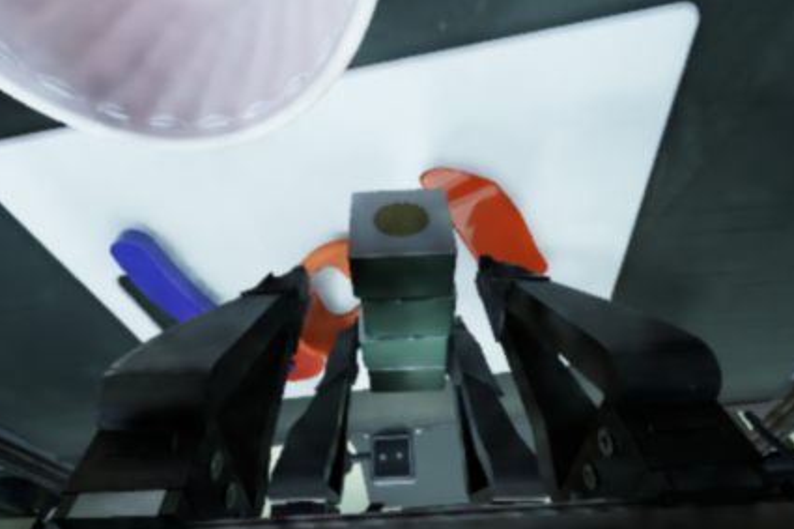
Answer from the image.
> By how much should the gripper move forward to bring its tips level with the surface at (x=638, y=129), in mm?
89 mm
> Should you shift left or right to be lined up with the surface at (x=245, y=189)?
left
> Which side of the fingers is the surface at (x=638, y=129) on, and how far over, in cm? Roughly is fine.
13 cm to the right
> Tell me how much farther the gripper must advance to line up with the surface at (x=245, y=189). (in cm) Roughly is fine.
10 cm
